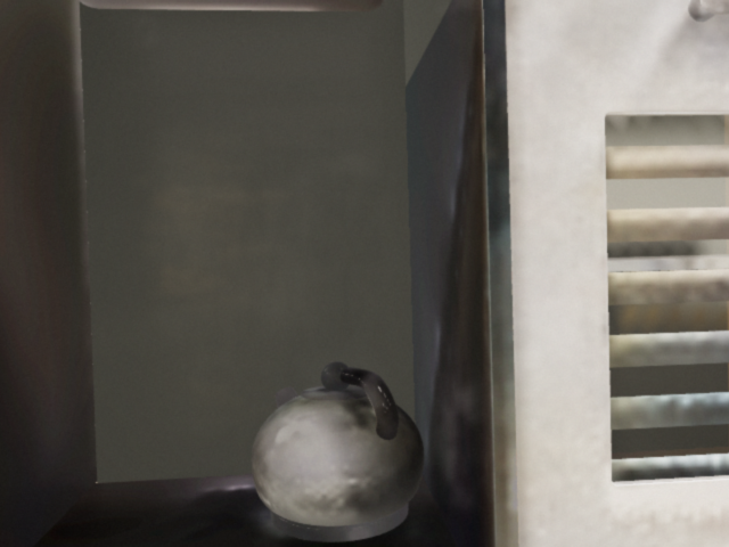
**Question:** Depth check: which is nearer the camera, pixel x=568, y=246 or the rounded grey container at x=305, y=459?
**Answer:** pixel x=568, y=246

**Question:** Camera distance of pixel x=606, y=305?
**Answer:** ~338 millimeters

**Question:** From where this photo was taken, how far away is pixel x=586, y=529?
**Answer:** ~340 millimeters

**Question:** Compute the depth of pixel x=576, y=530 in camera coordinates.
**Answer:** ~340 millimeters

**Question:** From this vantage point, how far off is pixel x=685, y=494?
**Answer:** ~343 millimeters

